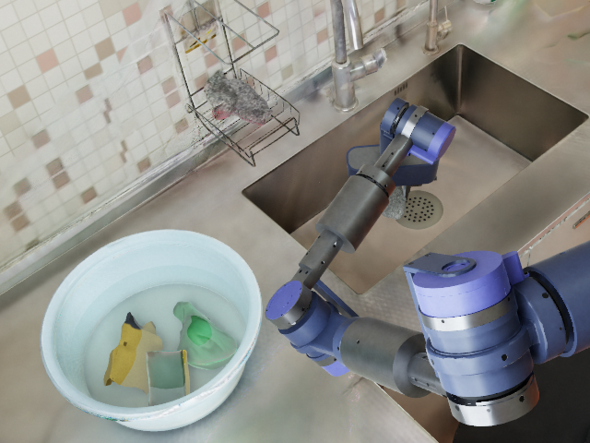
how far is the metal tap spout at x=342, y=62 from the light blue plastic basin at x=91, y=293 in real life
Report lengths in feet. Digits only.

2.2

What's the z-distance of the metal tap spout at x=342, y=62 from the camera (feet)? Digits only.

5.5

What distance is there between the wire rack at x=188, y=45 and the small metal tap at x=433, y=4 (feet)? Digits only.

1.9

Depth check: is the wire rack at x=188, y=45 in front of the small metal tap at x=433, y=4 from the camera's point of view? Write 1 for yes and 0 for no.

1

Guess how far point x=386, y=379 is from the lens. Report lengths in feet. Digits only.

3.3

